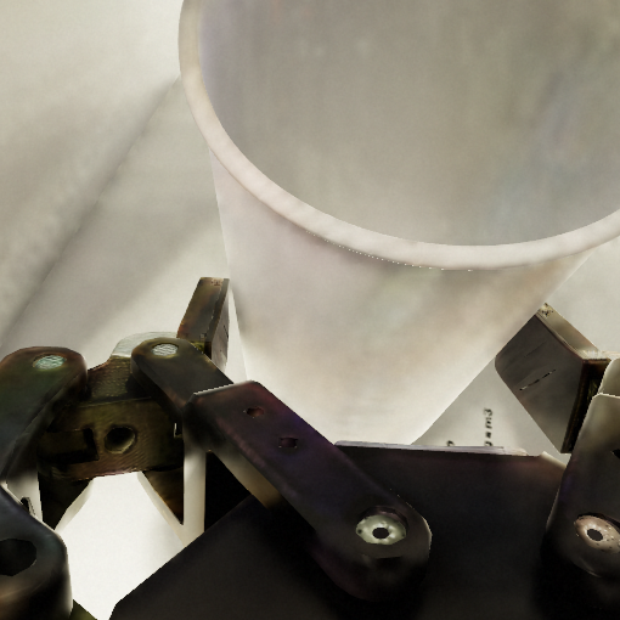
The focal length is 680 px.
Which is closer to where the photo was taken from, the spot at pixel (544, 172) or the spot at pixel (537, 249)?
the spot at pixel (537, 249)
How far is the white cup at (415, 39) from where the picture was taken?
153 mm
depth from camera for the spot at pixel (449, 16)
146 mm
